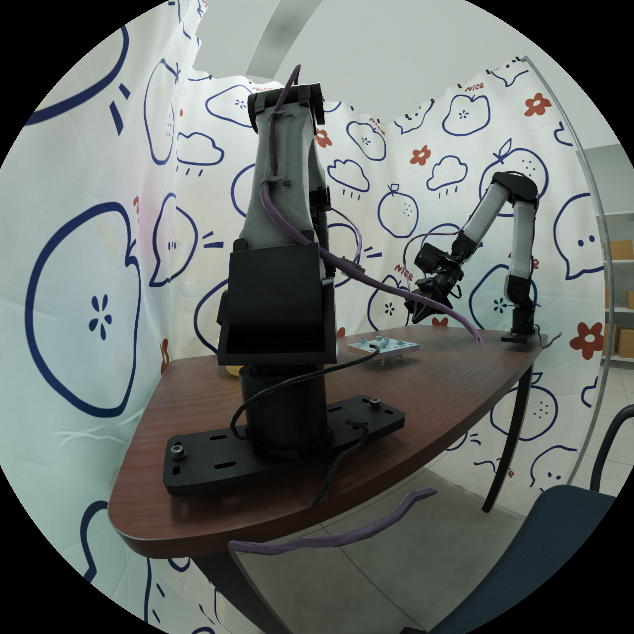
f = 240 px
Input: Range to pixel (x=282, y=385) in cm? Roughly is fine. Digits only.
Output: 14
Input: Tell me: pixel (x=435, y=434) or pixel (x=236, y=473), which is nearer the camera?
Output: pixel (x=236, y=473)
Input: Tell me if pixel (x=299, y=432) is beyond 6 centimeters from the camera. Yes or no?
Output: yes
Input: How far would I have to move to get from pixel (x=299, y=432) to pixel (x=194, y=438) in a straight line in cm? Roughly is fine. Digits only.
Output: 9
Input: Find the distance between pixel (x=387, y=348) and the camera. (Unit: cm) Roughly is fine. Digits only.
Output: 44
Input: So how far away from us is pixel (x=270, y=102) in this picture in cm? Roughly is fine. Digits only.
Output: 20
